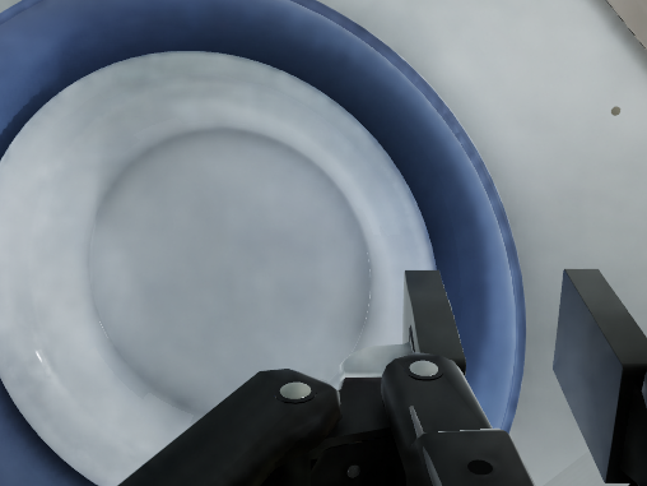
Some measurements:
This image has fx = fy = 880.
Q1. Pick the nearer of pixel x=277, y=413 and pixel x=217, y=133.
A: pixel x=277, y=413 B: pixel x=217, y=133
A1. A

Q2. What is the depth value of pixel x=287, y=324?
A: 0.273 m B: 0.477 m C: 0.157 m
A2. A

Q3. How far does the camera sit from pixel x=312, y=301?
A: 0.270 m B: 1.178 m C: 0.130 m D: 0.564 m
A3. A

Q4. What depth does the camera see pixel x=167, y=288 at?
A: 0.393 m B: 0.279 m C: 0.198 m D: 0.553 m
A4. B

